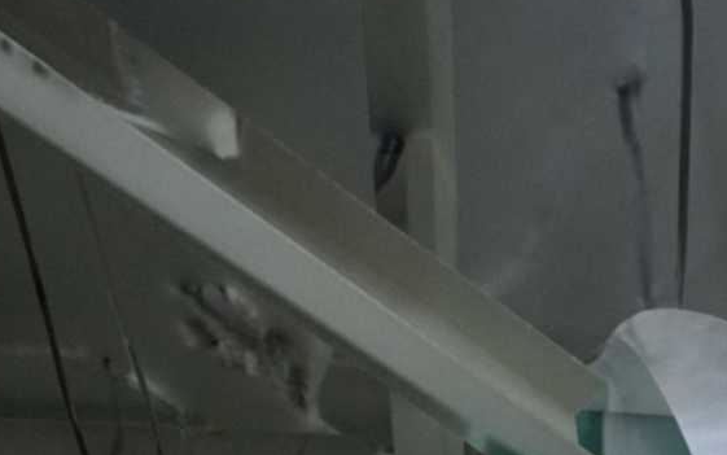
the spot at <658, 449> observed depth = 44.0 cm.
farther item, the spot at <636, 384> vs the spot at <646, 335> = The spot at <636, 384>.
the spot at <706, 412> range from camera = 27.1 cm.
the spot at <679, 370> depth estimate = 30.5 cm.
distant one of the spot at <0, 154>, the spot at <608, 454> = The spot at <0, 154>.
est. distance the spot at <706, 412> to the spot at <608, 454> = 19.9 cm.
